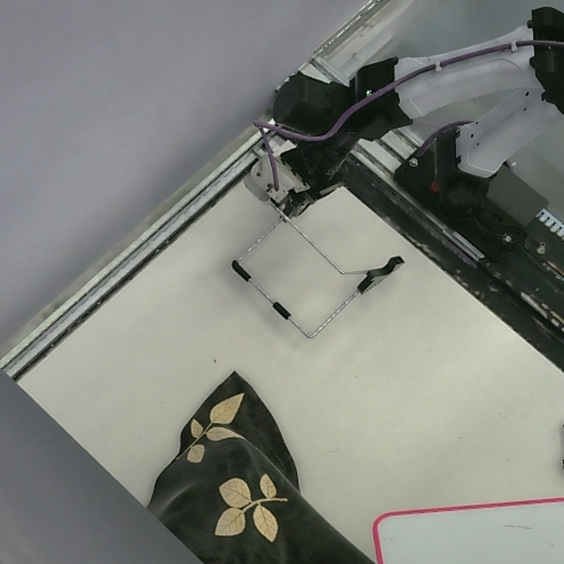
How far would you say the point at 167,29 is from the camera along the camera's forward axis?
1745 millimetres

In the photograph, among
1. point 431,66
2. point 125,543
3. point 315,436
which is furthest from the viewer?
point 315,436

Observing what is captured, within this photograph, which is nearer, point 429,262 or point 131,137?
point 131,137

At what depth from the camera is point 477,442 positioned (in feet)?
6.398

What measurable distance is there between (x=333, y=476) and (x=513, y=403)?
0.268 m

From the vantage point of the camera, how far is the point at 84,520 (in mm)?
1139

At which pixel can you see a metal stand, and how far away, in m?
(364,285), 1.975 m

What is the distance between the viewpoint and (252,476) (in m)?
1.759

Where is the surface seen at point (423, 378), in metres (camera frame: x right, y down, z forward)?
(0.191, 0.130, 1.983)

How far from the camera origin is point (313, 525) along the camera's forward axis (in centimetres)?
172.9

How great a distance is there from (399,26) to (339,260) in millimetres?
403

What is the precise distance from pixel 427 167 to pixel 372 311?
9.35 inches

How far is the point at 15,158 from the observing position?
5.459 ft

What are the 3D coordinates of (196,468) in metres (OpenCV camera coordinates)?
(-0.106, 0.232, 1.824)

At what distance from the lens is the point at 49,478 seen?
1.125 meters

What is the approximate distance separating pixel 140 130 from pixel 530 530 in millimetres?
714

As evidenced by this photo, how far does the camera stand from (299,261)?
2.043 m

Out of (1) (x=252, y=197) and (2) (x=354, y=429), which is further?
(1) (x=252, y=197)
